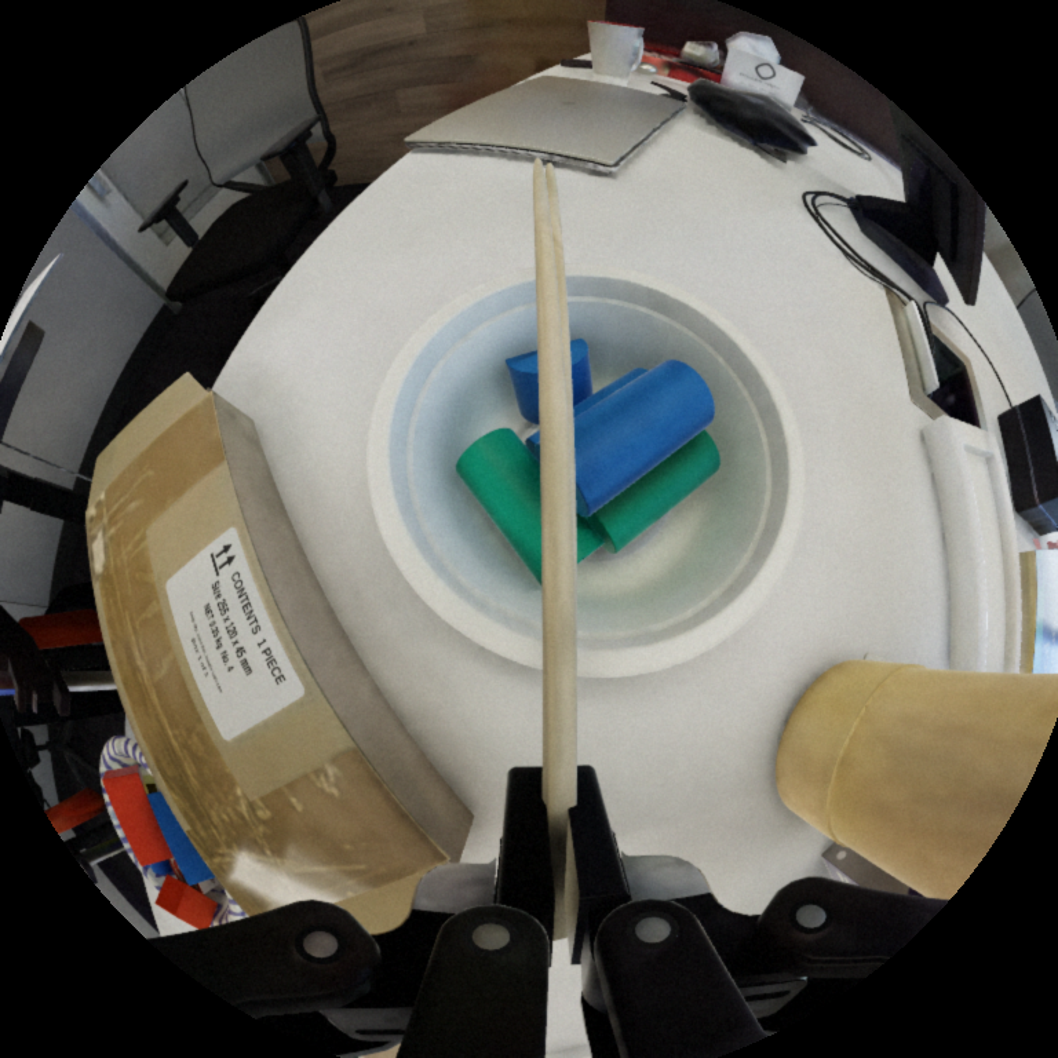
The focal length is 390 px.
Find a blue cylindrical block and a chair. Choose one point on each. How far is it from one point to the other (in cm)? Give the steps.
Blue cylindrical block: at (641, 426), depth: about 11.5 cm
Chair: at (289, 201), depth: about 62.2 cm
Offset across the image: about 107.3 cm
Depth offset = 62.2 - 11.5 = 50.7 cm
Straight-line distance = sqrt(offset across the image^2 + depth offset^2) = sqrt(107.3^2 + 50.7^2) = 118.7 cm
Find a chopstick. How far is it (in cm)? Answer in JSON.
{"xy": [561, 529], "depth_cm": 6.3}
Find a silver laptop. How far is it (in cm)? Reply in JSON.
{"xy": [606, 134], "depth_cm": 23.0}
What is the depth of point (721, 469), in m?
0.154
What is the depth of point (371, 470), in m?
0.117
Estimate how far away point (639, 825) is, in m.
0.144
